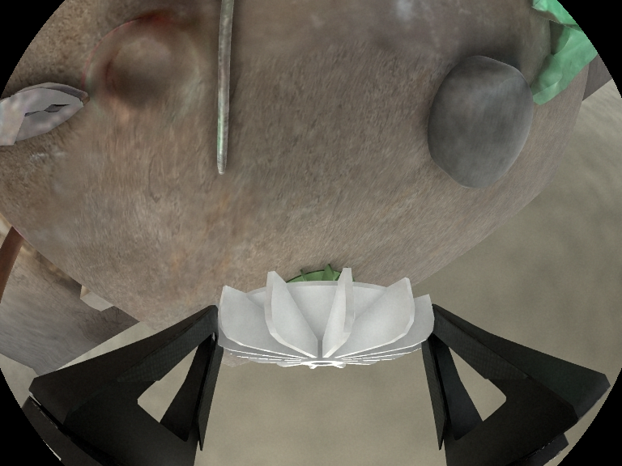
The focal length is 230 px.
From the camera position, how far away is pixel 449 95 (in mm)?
116

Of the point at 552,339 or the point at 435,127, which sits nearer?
the point at 435,127

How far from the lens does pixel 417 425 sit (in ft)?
2.479

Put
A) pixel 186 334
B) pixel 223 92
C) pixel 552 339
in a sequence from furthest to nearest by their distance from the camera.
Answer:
1. pixel 552 339
2. pixel 223 92
3. pixel 186 334

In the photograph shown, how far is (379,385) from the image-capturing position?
94.4 centimetres

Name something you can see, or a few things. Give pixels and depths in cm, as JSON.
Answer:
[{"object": "long thin rod", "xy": [225, 90], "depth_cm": 8.7}, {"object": "white impeller", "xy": [287, 329], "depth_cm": 7.1}, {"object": "pliers", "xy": [82, 101], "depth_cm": 5.5}]

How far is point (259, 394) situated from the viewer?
1113 mm

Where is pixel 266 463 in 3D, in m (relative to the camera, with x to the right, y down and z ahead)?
(-0.254, 1.304, 0.839)

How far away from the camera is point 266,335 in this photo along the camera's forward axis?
8.3cm

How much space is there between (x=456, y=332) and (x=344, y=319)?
41 millimetres

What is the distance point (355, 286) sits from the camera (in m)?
0.076

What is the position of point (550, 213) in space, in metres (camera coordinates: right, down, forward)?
(1.585, -0.131, 0.961)

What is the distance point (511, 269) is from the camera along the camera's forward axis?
0.954 metres

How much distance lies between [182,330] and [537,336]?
1.449 meters

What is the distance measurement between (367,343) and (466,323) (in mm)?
38

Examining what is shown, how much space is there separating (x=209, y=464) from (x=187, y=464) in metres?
1.777

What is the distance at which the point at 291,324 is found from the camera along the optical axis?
0.074 meters

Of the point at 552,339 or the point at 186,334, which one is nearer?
the point at 186,334
